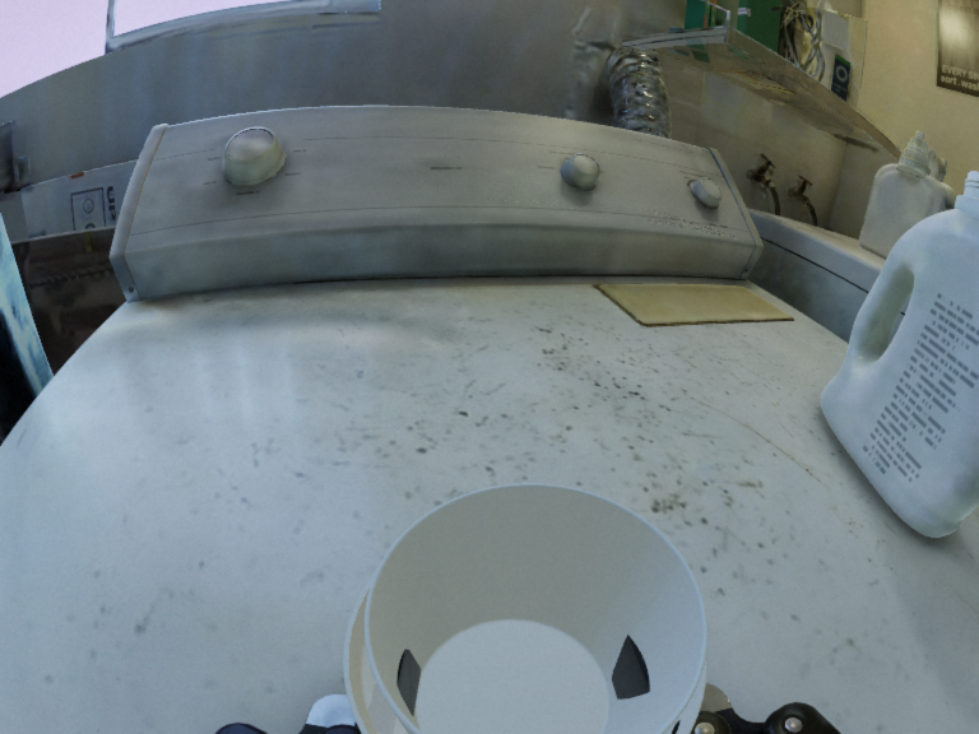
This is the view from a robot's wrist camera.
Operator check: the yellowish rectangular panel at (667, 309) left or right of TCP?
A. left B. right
B
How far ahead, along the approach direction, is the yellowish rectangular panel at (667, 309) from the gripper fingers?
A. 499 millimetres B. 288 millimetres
B
